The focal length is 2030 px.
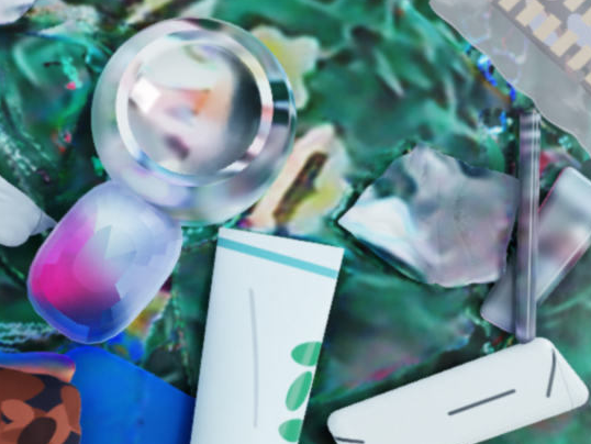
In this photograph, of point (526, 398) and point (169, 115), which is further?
point (526, 398)

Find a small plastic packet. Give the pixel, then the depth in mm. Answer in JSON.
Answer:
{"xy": [448, 217], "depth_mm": 639}

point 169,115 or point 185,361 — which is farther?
point 185,361

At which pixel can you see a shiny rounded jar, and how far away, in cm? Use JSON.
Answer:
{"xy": [205, 155], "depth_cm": 57.8}

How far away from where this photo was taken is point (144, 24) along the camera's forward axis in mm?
644

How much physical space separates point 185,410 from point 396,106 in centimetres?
11.7

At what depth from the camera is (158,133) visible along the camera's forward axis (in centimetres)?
57.8

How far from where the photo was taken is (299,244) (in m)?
0.64

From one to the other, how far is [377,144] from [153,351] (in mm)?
97

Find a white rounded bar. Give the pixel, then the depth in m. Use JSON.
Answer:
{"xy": [387, 419], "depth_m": 0.629}

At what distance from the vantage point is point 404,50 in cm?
64.8

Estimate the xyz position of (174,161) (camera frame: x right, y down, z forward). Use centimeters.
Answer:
(-3.5, -1.7, 57.6)

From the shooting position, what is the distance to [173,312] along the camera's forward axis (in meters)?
0.64

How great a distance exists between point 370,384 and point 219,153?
105 mm

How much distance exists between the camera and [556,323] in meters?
0.65

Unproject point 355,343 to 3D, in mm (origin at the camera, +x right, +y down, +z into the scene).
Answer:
(19, 38, 642)

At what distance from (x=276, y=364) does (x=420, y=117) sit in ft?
0.31

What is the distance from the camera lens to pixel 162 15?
0.65m

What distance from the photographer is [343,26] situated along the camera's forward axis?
0.65 meters

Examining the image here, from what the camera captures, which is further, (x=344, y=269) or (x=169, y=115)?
(x=344, y=269)
